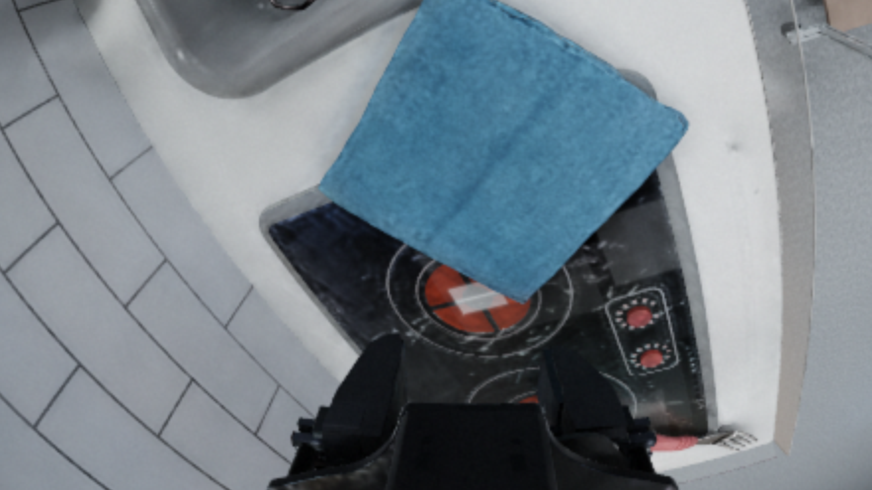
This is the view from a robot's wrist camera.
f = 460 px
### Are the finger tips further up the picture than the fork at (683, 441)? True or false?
true

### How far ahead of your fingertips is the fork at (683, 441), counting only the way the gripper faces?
around 0.072 metres

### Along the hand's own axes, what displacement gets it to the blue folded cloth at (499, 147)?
right 0.010 metres, up 0.070 metres and forward 0.034 metres

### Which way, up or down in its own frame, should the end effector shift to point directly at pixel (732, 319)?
down

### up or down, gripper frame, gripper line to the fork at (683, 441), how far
down 0.131 metres

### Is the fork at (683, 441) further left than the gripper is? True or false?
false

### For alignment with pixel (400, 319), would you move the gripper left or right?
left

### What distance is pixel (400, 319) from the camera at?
around 0.236 metres

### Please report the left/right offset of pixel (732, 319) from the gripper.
right 0.139 metres

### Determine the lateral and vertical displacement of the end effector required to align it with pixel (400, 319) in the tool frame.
left 0.039 metres and down 0.028 metres

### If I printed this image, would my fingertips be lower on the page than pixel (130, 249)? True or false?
true

